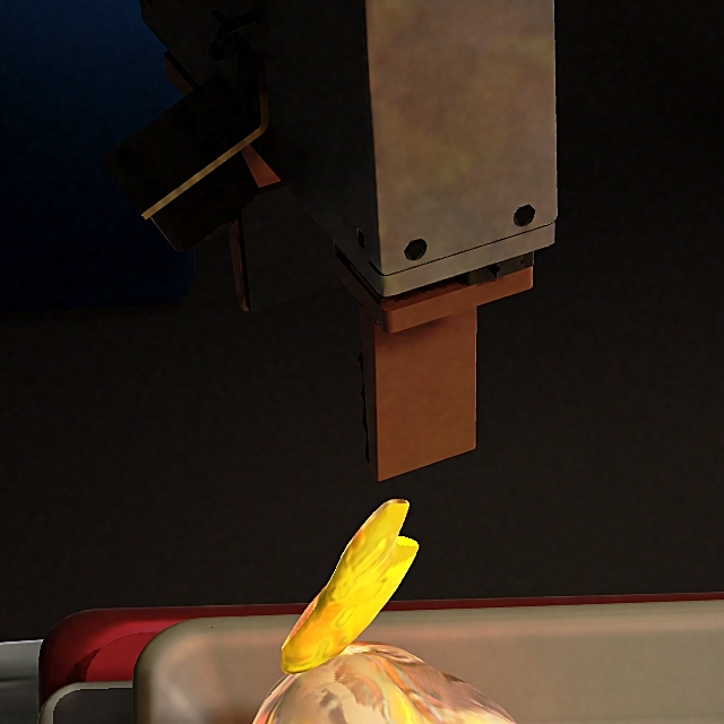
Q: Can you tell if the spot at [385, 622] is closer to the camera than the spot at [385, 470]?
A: No
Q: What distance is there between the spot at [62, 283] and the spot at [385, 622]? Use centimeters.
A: roughly 145 centimeters
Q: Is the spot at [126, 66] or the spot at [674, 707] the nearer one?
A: That's the spot at [674, 707].
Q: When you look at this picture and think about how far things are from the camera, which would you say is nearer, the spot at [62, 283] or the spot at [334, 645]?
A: The spot at [334, 645].
